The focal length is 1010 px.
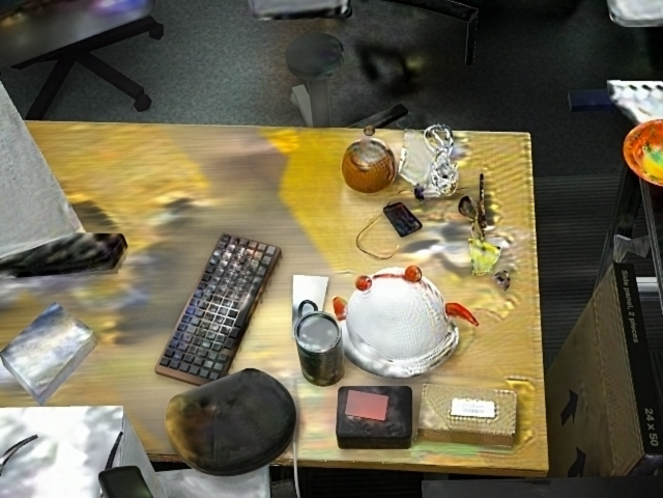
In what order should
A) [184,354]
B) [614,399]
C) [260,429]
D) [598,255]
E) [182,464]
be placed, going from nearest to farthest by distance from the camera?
[260,429]
[184,354]
[614,399]
[182,464]
[598,255]

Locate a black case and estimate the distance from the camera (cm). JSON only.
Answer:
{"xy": [225, 425], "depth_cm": 166.3}

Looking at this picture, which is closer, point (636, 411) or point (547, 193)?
point (636, 411)

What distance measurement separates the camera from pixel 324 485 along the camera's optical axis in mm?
2459

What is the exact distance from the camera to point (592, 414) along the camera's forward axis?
6.686ft

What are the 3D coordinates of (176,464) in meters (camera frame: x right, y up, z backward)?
(-0.386, -0.536, -2.516)

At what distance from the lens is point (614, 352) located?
195.2cm

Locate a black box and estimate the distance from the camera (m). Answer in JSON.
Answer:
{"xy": [369, 415], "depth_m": 1.672}

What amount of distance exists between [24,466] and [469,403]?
28.16 inches

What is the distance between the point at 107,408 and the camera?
56.45 inches

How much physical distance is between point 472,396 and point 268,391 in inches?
13.48

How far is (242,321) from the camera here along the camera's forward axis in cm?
183.7

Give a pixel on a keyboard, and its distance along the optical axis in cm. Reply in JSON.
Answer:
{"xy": [233, 263], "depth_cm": 192.3}

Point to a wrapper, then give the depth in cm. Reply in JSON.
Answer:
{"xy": [484, 257], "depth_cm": 190.1}

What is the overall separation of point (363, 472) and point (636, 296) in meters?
0.853

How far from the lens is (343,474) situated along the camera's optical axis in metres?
2.472

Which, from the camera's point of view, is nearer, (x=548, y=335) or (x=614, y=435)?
(x=614, y=435)

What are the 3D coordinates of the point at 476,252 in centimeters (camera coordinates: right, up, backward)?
(27.3, -0.7, -190.9)

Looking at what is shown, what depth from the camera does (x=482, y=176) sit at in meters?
2.022

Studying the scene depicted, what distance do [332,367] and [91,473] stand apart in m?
0.485

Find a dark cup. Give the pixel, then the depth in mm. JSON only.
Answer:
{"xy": [327, 346], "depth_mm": 1680}

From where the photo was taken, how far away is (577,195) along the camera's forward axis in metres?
2.948
